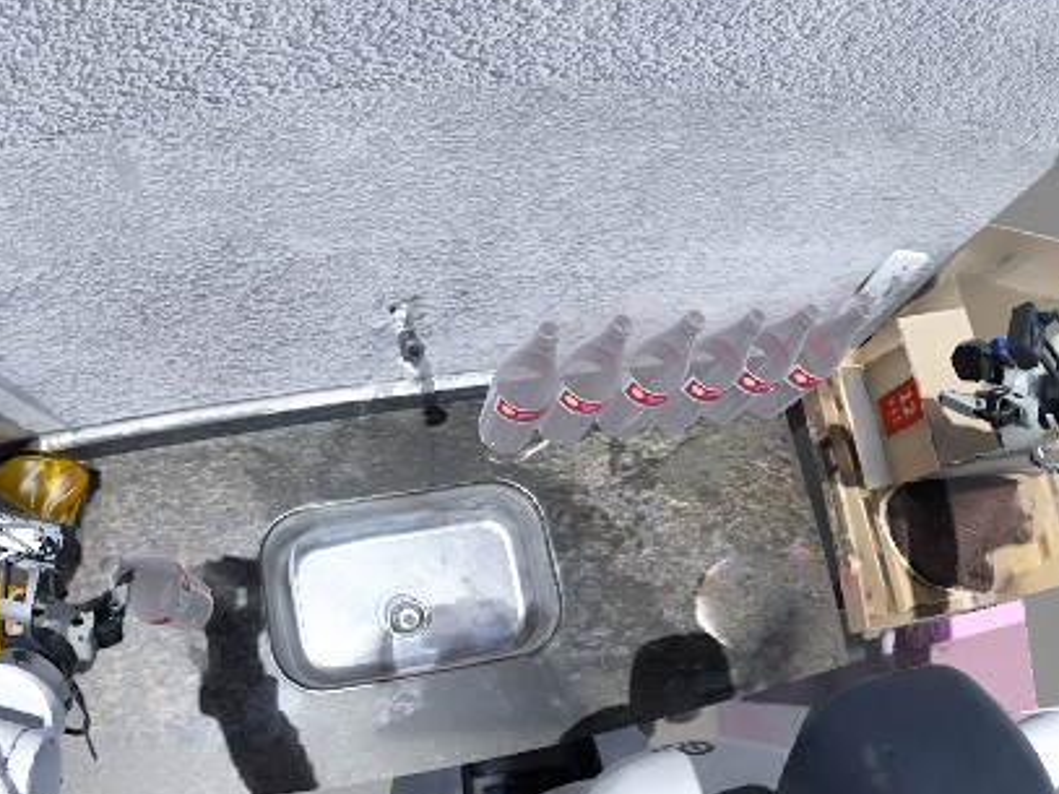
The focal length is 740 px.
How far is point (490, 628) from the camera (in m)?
1.19
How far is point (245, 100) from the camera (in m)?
0.48
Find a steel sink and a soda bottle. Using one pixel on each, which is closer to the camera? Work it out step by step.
Steel sink: pixel (342, 628), depth ≈ 115.6 cm
Soda bottle: pixel (571, 412), depth ≈ 99.6 cm
Depths: 99.6 < 115.6
Closer: soda bottle
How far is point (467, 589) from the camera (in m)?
1.20
